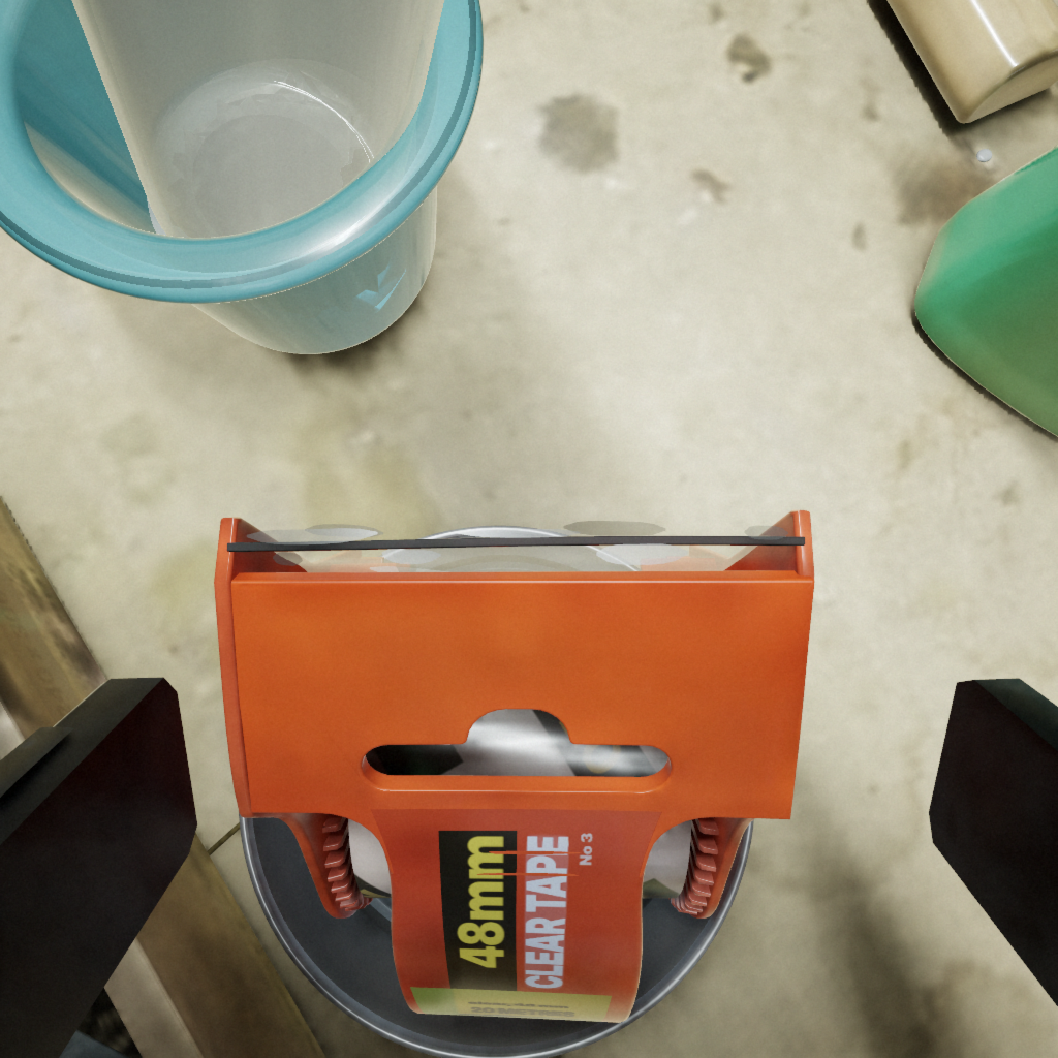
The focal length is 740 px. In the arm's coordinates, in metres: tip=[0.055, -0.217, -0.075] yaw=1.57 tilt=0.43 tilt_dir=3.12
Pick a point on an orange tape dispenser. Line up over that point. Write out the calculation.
Orange tape dispenser: pixel (518, 744)
Where the gripper would land: (552, 687)
Error right in the picture: about -0.005 m
Error up in the picture: about -0.008 m
Picture right, in the arm's axes = (cos(yaw), sin(yaw)) = (cos(1.57), sin(1.57)) = (0.001, 1.000)
Picture up, in the arm's axes = (-sin(yaw), cos(yaw)) = (-1.000, 0.001)
Move = error right * picture right + error up * picture up = -0.005 * (0.001, 1.000) + (-0.008) * (-1.000, 0.001) = (0.008, -0.005) m
Goal = tip + move = (0.055, -0.217) + (0.008, -0.005) = (0.063, -0.222) m
Length of the move = sqrt(0.008^2 + (-0.005)^2) = 0.009 m
Lined up to begin with (within 0.02 m)? 0.009 < 0.02, so yes
